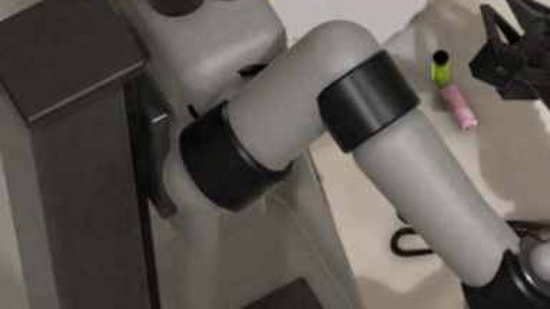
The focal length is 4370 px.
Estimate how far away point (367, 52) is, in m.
4.019
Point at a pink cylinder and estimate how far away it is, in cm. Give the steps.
Location: (464, 119)
Edge pixels: (446, 85), (471, 128)
Size in the image = sqrt((471 - 446)^2 + (128 - 85)^2) = 50 px
Actual size ≈ 5.2 cm
Depth = focal length * actual size / size in the image = 4370 * 5.2 / 50 = 454.5 cm
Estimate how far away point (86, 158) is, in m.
4.171
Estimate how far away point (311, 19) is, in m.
4.630
